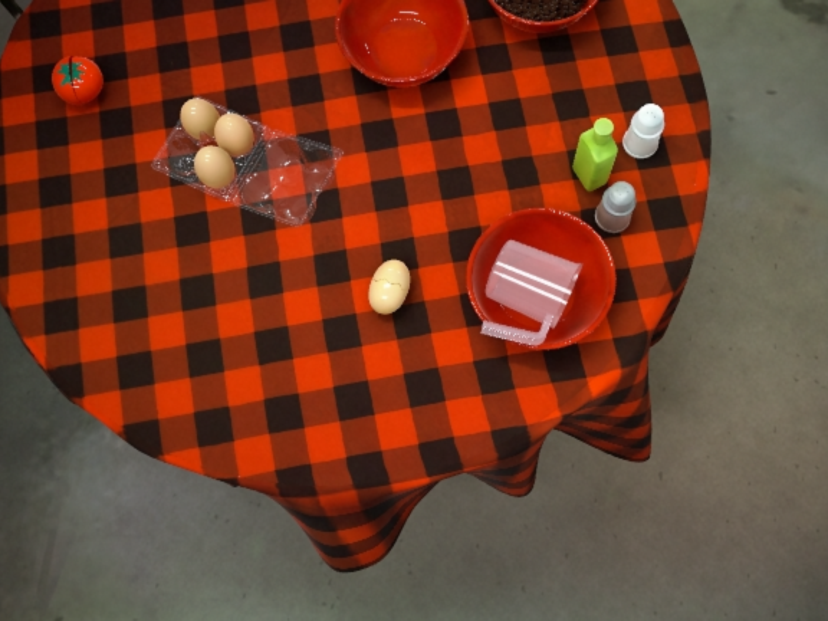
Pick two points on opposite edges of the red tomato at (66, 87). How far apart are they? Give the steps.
True size ≈ 5.1 cm
Opposite edges: (60, 60), (70, 103)
Size in pixels = √((70 − 60)² + (103 − 60)²) = 44 px
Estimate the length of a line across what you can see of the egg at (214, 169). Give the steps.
True size ≈ 5.0 cm
Opposite edges: (214, 146), (214, 188)
Size in pixels = 188 − 146 = 42 px
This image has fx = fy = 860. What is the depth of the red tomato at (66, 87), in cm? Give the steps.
Depth = focal length × true size / size in pixels = 860 × 5.1 / 44 = 99.7 cm
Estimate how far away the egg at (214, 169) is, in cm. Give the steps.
Depth = focal length × true size / size in pixels = 860 × 5.0 / 42 = 102.4 cm
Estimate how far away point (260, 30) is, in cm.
110.4
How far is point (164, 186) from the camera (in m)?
1.045
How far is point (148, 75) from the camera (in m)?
1.090
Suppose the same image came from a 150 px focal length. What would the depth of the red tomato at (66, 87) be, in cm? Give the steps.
Depth = focal length × true size / size in pixels = 150 × 5.1 / 44 = 17.4 cm
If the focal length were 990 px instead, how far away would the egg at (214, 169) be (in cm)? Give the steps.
Depth = focal length × true size / size in pixels = 990 × 5.0 / 42 = 117.9 cm
